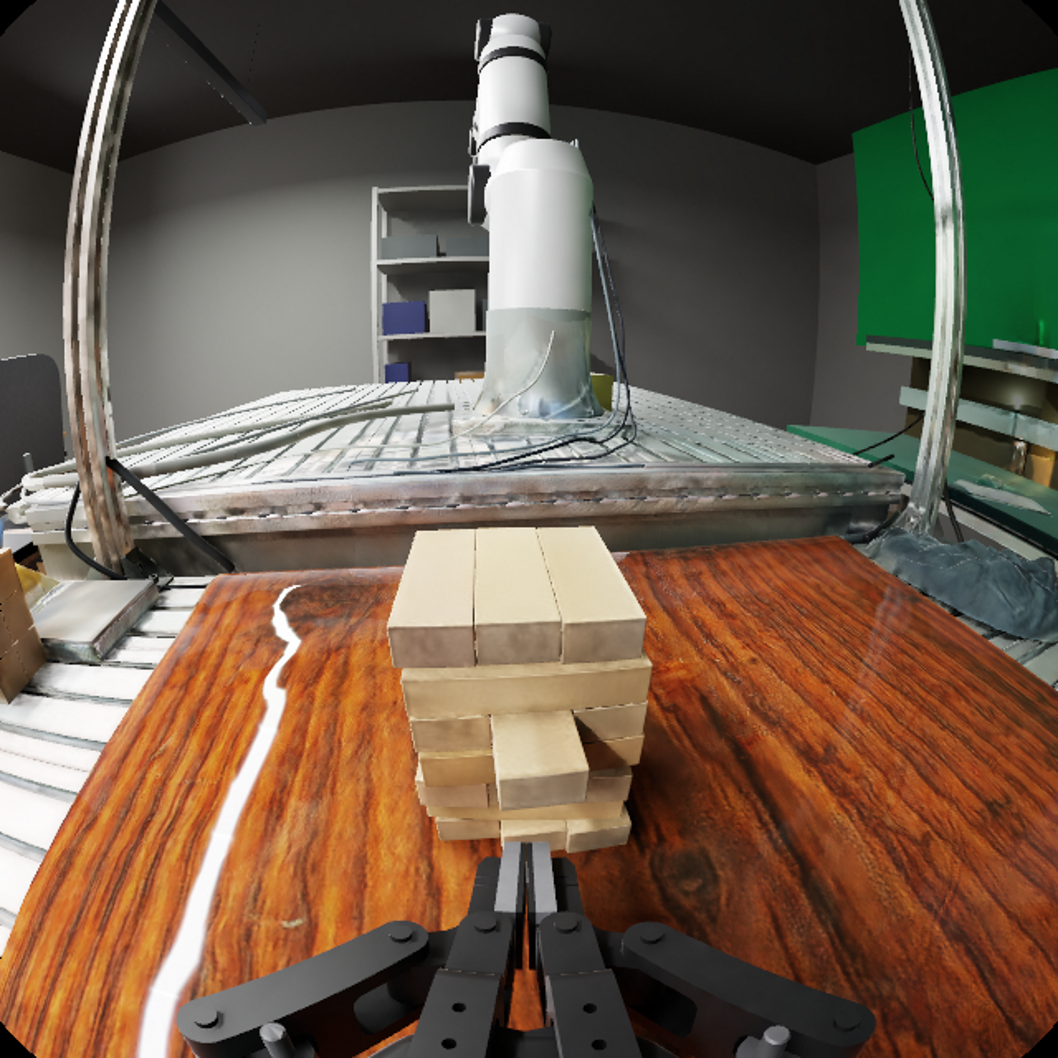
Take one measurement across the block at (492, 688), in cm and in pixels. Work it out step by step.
Physical size ≈ 7.4 cm
Edge pixels: (403, 696), (651, 675)
Size in the image = √((651 - 403)² + (696 - 675)²) = 249 px
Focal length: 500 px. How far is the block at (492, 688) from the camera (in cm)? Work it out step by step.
Depth = focal length × physical size / size in the image = 500 × 7.4 / 249 = 14.9 cm
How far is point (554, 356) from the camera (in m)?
0.578
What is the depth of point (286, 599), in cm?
34.4
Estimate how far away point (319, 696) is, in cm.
25.2
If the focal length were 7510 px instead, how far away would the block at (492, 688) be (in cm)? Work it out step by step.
Depth = focal length × physical size / size in the image = 7510 × 7.4 / 249 = 223.2 cm
